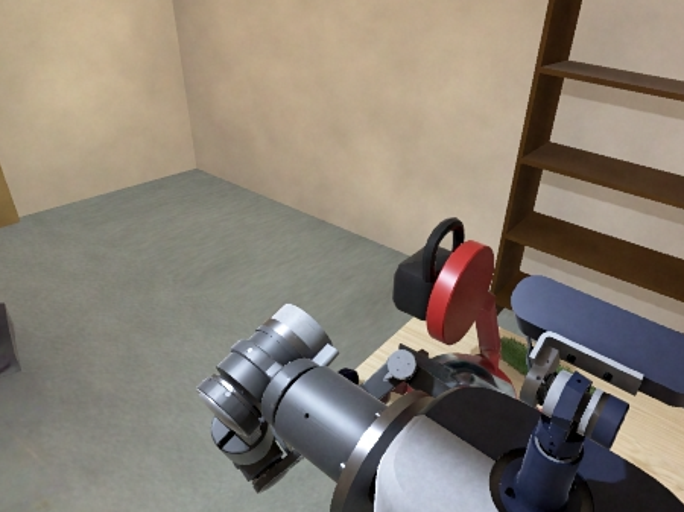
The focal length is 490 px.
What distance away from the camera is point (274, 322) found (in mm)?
684

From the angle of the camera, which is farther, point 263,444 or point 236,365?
point 263,444

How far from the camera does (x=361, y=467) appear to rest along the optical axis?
19.15 inches

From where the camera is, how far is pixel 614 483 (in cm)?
40.6

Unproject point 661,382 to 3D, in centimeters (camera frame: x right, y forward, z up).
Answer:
(22.5, 31.0, -9.0)

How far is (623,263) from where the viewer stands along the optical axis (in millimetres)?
2221

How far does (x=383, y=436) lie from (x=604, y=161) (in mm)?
2267

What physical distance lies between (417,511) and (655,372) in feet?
0.727

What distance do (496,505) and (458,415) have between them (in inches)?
3.73

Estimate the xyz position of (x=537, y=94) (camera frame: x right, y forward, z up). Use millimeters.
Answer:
(901, 2125, 740)

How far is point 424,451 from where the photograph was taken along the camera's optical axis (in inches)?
17.54

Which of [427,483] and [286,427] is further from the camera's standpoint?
[286,427]

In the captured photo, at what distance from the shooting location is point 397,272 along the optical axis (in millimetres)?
1057

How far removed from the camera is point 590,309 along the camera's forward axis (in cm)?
35.5

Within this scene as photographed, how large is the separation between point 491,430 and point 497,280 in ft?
7.531

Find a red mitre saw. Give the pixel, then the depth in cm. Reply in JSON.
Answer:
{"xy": [437, 269], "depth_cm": 103.5}

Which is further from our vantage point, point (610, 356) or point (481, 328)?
point (481, 328)

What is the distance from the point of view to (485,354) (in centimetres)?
130.1
